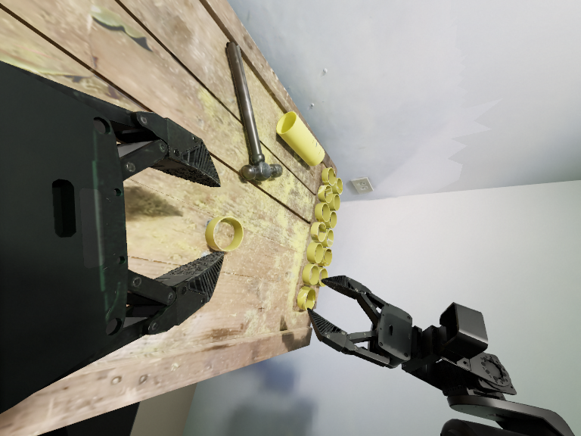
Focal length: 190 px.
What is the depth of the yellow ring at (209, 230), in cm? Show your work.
True size ≈ 5.5 cm
Edge pixels: (205, 234), (243, 234)
Size in the image = 243 - 205 = 38 px
Depth = focal length × true size / size in the image = 190 × 5.5 / 38 = 27.5 cm
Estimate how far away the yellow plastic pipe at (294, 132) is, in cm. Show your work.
True size ≈ 11.4 cm
Edge pixels: (280, 117), (317, 155)
Size in the image = √((317 - 280)² + (155 - 117)²) = 53 px
Depth = focal length × true size / size in the image = 190 × 11.4 / 53 = 40.9 cm
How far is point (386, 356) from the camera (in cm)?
28.8
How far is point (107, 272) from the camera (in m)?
0.063
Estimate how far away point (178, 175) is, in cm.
15.4
